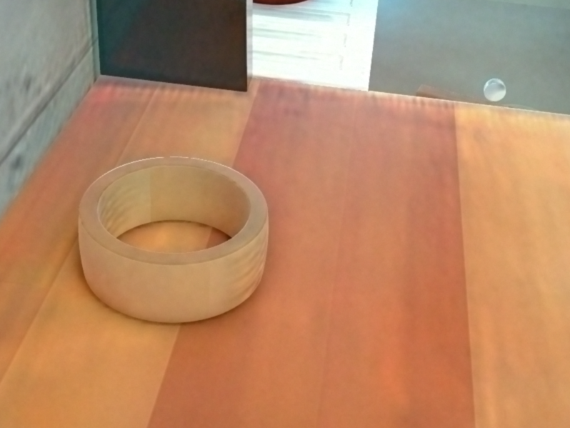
- sensor-to-pale wooden ring at (151,193) distance (centimeters): 20.2
- farther target (point (101,117), point (506,307)): point (101,117)
- point (182,126) depth (centimeters): 24.6
- point (506,378) camera depth (centimeters): 17.5
- sensor-to-point (78,164) distance (centimeters): 22.6
- point (332,326) distance from lens (centimeters): 18.3
